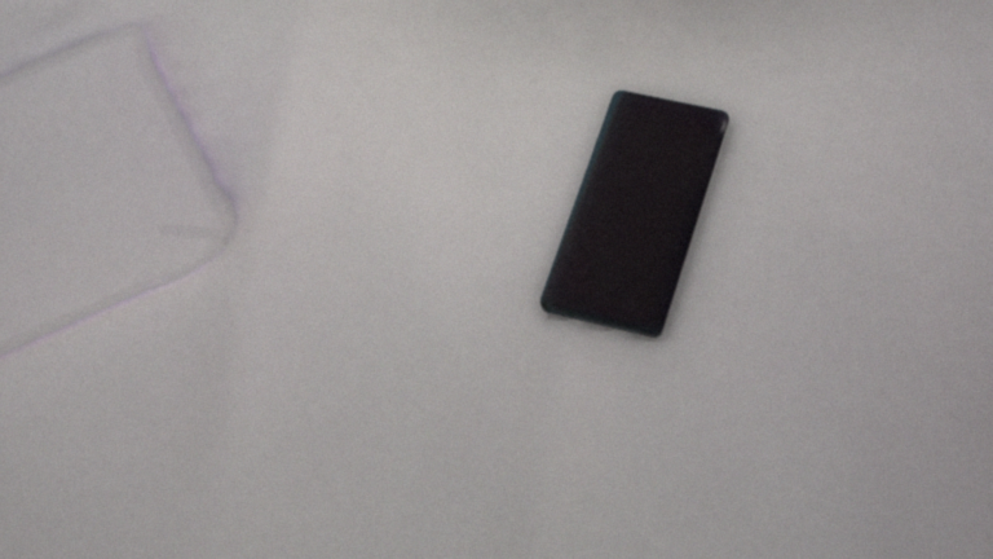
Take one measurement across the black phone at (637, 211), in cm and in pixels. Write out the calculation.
Physical size ≈ 7.2 cm
Opposite edges: (578, 193), (695, 230)
Apparent size = √((695 - 578)² + (230 - 193)²) = 123 px
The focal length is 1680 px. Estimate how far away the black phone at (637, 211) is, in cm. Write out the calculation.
Distance from the camera = focal length · physical size / apparent size = 1680 · 7.2 / 123 = 98.3 cm
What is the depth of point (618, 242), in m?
0.958
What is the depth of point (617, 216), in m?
0.967
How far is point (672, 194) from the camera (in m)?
0.970
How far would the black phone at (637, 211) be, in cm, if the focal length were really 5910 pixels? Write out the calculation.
Distance from the camera = focal length · physical size / apparent size = 5910 · 7.2 / 123 = 346.0 cm
